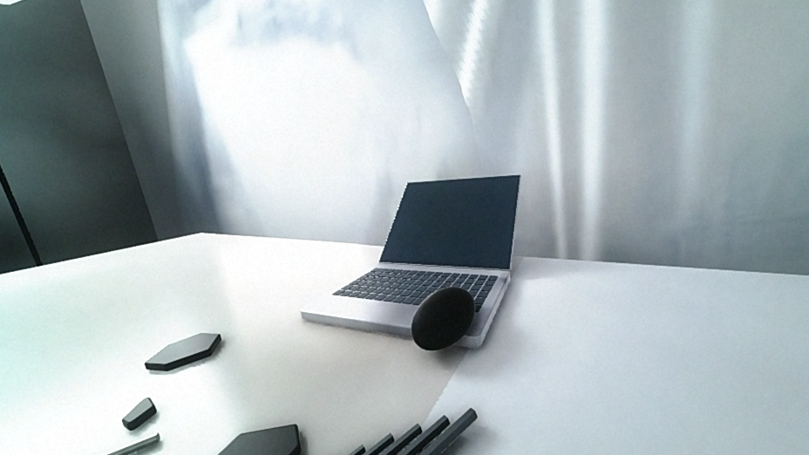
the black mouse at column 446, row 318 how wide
0.056 meters

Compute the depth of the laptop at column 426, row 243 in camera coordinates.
0.509 meters.

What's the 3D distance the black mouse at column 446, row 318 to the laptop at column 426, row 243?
I get 0.252 meters.

